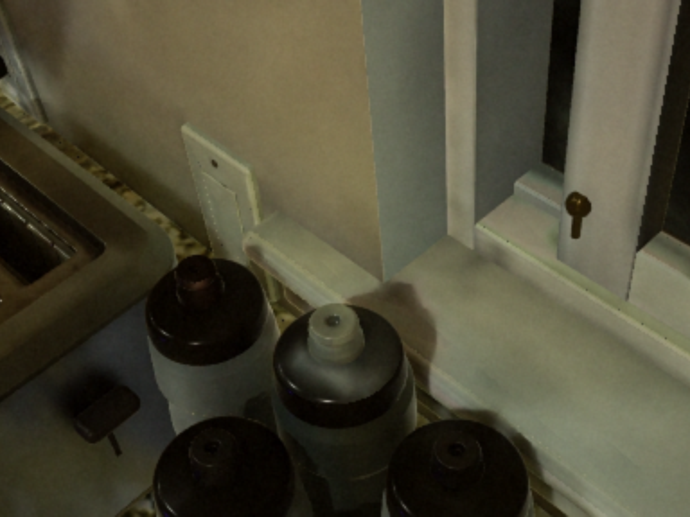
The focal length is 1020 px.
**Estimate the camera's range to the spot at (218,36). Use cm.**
55

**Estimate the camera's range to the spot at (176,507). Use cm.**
46

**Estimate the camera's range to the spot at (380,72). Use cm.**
47

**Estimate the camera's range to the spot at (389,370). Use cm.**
47

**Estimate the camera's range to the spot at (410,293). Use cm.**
56

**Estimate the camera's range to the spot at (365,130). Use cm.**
49

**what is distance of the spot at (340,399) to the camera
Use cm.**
47

